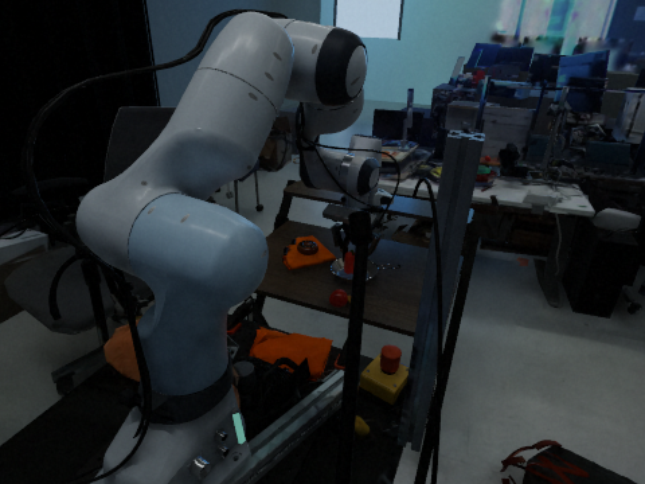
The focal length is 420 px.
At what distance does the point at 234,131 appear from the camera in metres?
0.47

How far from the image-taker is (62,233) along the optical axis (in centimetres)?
41.1

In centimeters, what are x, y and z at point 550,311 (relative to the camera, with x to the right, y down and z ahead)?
(125.7, 38.1, 228.1)

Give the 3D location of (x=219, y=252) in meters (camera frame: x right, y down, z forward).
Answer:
(-0.099, 0.010, 0.406)

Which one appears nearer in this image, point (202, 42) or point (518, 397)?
point (202, 42)

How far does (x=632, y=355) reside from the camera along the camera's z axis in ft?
6.47

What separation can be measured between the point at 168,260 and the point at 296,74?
0.32 meters

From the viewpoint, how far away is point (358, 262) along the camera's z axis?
45.4cm

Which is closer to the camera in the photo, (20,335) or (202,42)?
(202,42)

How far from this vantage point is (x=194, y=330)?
48.0 cm

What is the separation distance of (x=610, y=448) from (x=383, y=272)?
114.4 cm

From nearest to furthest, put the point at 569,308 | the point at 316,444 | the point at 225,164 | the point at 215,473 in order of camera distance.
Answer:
the point at 225,164
the point at 215,473
the point at 316,444
the point at 569,308

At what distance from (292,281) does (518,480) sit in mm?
1044

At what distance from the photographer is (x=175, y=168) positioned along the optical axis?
1.582 feet

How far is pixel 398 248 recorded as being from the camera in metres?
1.36

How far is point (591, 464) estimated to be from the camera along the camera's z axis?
1327 millimetres

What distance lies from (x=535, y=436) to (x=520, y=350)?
503 mm
